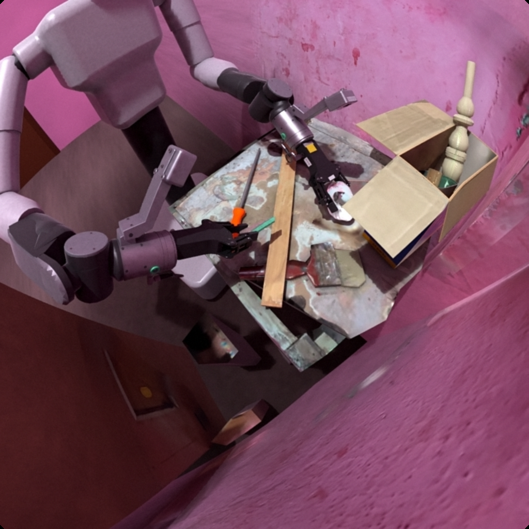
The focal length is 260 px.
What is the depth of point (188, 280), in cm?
103.7
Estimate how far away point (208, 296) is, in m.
1.157
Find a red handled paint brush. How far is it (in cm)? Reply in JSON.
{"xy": [321, 262], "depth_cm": 48.0}
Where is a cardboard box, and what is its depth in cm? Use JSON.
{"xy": [407, 215], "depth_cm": 28.8}
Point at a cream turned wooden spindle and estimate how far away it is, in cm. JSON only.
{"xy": [458, 141], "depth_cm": 32.8}
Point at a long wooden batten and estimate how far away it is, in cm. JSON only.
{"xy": [280, 227], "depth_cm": 51.4}
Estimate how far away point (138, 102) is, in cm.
49.6
